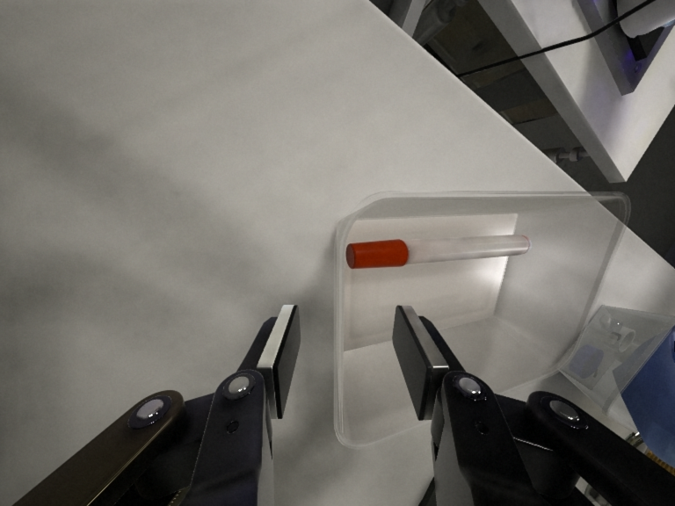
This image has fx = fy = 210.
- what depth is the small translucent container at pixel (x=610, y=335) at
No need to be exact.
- That's 22 cm.
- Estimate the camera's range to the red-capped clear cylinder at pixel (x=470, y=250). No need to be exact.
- Somewhere near 13 cm.
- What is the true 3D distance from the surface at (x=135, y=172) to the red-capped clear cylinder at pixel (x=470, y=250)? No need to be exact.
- It's about 17 cm.
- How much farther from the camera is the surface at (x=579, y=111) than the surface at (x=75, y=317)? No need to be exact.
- The surface at (x=579, y=111) is farther by 26 cm.
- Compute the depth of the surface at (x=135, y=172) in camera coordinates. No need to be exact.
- 8 cm or so.
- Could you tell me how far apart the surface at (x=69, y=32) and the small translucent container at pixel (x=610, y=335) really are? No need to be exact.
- Roughly 43 cm in a straight line.
